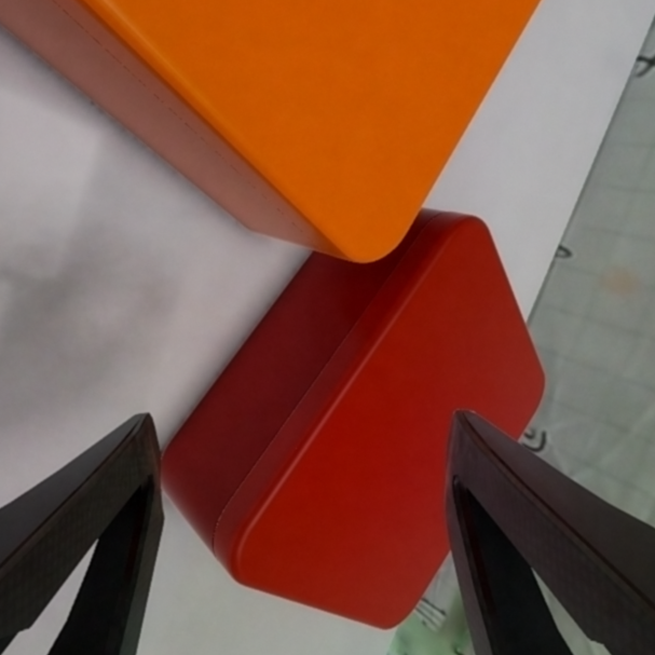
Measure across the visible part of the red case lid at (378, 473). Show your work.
True size: about 17.8 cm
Edges: (289, 600), (511, 288)
Apparent size = sqrt((511 - 289)^2 + (600 - 288)^2) = 383 px
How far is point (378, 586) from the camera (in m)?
0.255
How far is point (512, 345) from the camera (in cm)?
26.5
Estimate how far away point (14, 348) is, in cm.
17.3
